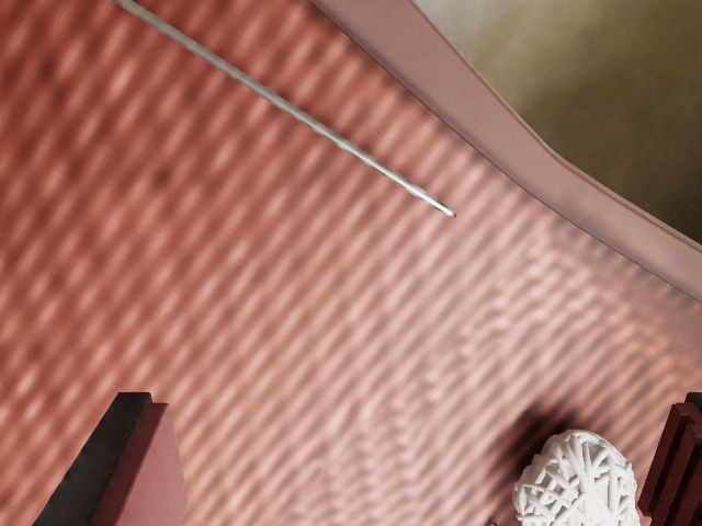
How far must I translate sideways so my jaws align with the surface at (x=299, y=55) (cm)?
left by 2.2 cm
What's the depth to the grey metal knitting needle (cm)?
~13.5 cm
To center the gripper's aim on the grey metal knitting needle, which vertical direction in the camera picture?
up
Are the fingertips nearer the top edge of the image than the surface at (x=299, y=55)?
no
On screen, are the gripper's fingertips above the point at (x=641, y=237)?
no
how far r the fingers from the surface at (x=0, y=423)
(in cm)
~12.5 cm
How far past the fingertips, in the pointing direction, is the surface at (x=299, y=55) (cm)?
~6.9 cm
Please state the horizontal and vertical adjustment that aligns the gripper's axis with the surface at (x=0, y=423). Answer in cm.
left by 10.7 cm and down by 4.6 cm
